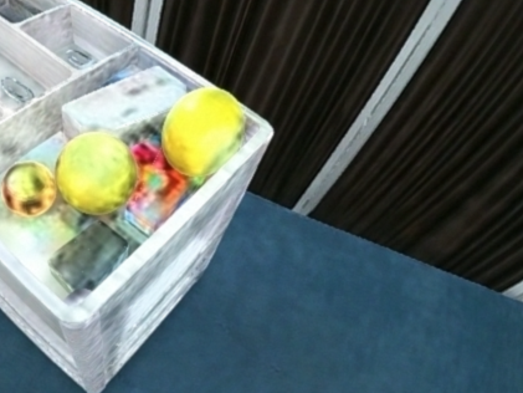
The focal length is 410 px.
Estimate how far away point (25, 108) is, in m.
0.17
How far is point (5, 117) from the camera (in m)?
0.16
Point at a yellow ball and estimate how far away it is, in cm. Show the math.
Location: (85, 168)
Edge pixels: (67, 144), (125, 202)
Size in pixels = √((125 − 67)² + (202 − 144)²) = 82 px
Actual size ≈ 3.3 cm
Depth = focal length × actual size ÷ size in pixels = 410 × 3.3 ÷ 82 = 16.5 cm
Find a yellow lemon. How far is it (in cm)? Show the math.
Location: (211, 133)
Edge pixels: (170, 164), (235, 98)
Size in pixels = √((235 − 170)² + (164 − 98)²) = 93 px
Actual size ≈ 4.0 cm
Depth = focal length × actual size ÷ size in pixels = 410 × 4.0 ÷ 93 = 17.6 cm
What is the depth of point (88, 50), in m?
0.24
